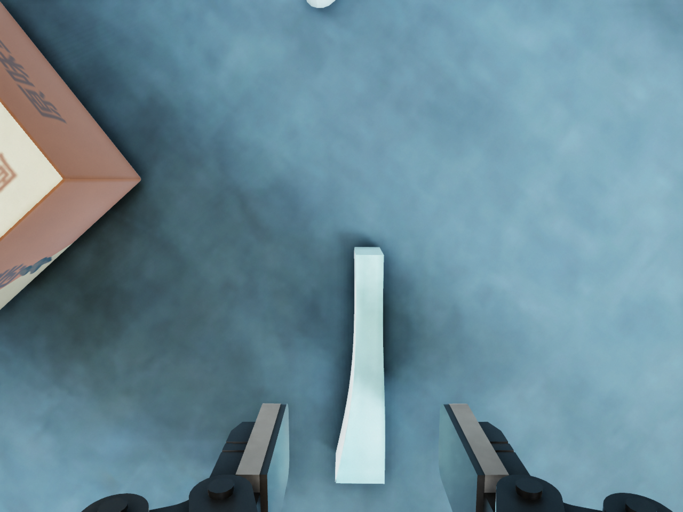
Relative to the camera, the spot at pixel column 350, row 212 sits at a depth of 17.7 centimeters.
The distance from the camera to the spot at pixel column 636, row 465 is 19.0 centimeters.
The spot at pixel column 594, row 156 is at a depth of 17.4 centimeters.
The photo places the spot at pixel column 111, row 89 at a depth of 17.1 centimeters.
As far as I can tell, the spot at pixel column 375, row 456 is 16.9 centimeters from the camera.
The spot at pixel column 357, row 224 is at a depth of 17.7 centimeters.
